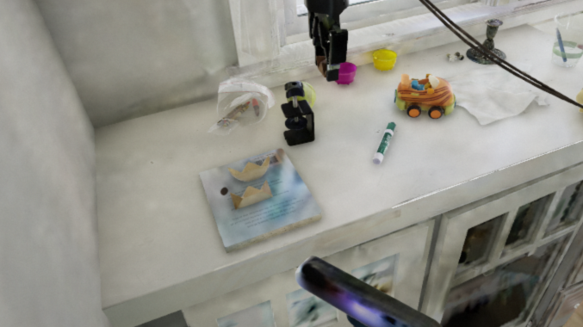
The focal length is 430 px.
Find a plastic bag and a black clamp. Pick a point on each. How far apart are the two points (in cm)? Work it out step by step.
Plastic bag: pixel (237, 106), depth ≈ 85.0 cm
Black clamp: pixel (302, 126), depth ≈ 82.0 cm
Offset across the image ≈ 13.6 cm
Depth offset = 85.0 − 82.0 = 3.0 cm
Total distance = √(offset across the image² + depth offset²) = √(13.6² + 3.0²) = 13.9 cm
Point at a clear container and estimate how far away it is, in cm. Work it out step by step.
Location: (573, 32)
Edges: (575, 67), (579, 13)
Span in pixels = √((579 − 575)² + (67 − 13)²) = 54 px
Actual span ≈ 12.4 cm
Distance from the camera = focal length × actual span / span in pixels = 430 × 12.4 / 54 = 98.7 cm
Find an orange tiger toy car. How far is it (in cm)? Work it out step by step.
Location: (429, 95)
Edges: (394, 93), (455, 98)
Span in pixels = √((455 − 394)² + (98 − 93)²) = 61 px
Actual span ≈ 12.1 cm
Distance from the camera = focal length × actual span / span in pixels = 430 × 12.1 / 61 = 85.3 cm
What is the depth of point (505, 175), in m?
0.771
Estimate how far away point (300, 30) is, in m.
1.016
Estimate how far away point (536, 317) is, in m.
1.382
